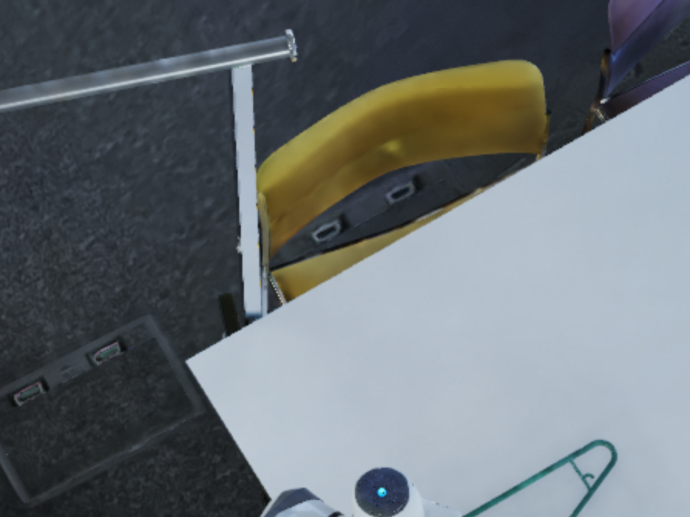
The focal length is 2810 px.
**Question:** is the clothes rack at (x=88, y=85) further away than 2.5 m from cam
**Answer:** yes

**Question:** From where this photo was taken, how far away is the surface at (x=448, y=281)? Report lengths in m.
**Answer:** around 4.08 m

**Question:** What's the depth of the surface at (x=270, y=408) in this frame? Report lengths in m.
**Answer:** around 4.01 m

